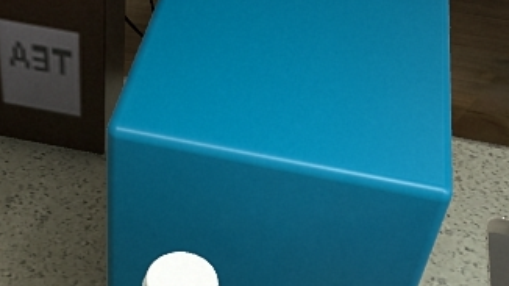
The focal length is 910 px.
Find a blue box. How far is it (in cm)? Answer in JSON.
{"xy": [278, 49], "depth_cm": 46.7}
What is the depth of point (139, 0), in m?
2.390
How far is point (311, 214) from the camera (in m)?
0.425
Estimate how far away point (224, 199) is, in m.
0.429
